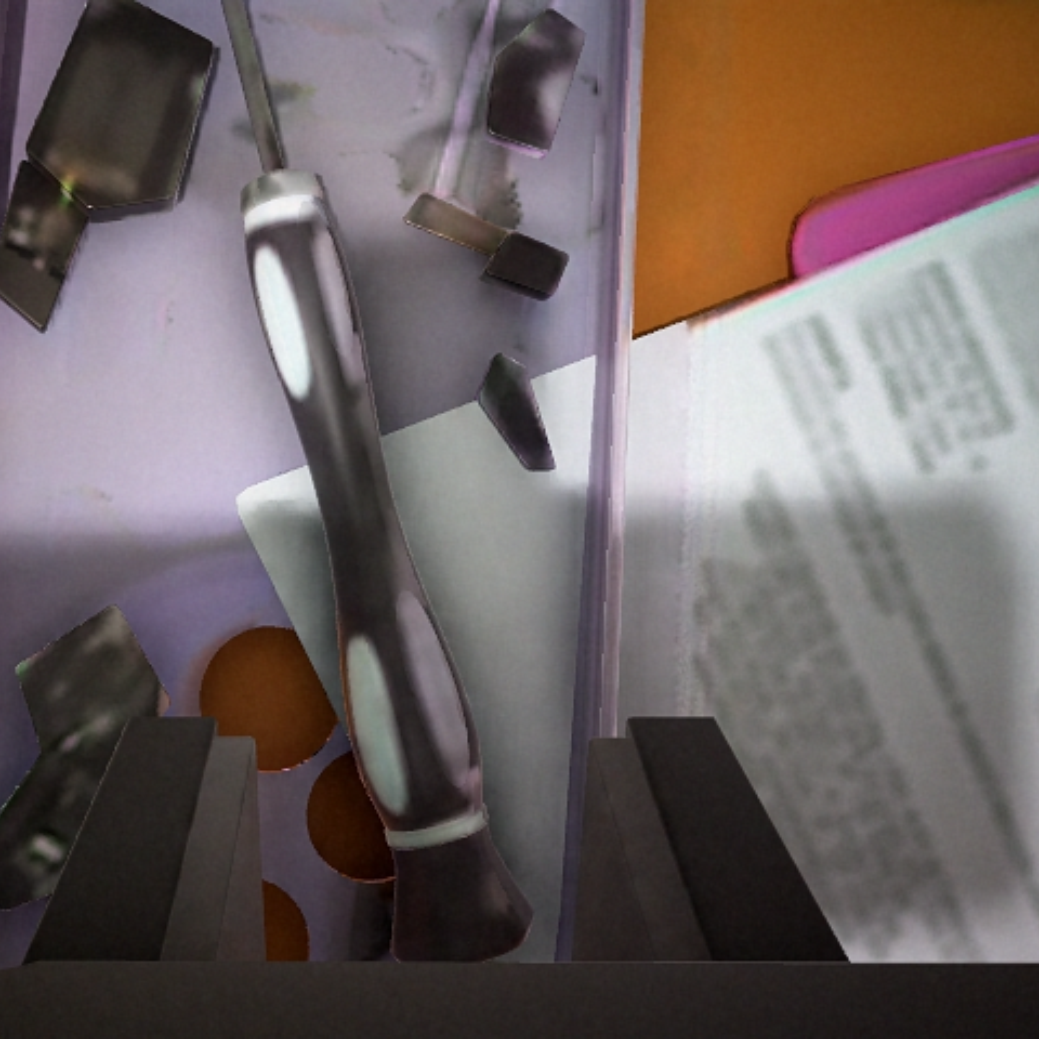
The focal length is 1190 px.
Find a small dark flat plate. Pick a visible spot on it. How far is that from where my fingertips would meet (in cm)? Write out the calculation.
Where the fingertips would meet: pixel (419, 876), depth ~ 9.4 cm
Small dark flat plate: pixel (537, 81), depth ~ 16.5 cm
Forward = object depth - fingertip depth = 16.5 - 9.4 = 7.1 cm
Right of the fingertips ~ 1.9 cm
Down from the fingertips ~ -8.9 cm
Total distance = sqrt(forward**2 + right**2 + down**2) = sqrt(7.1**2 + 1.9**2 + (-8.9)**2) = 11.5 cm
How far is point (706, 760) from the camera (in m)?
0.084
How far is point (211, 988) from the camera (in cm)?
2.0
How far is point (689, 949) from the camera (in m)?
0.068
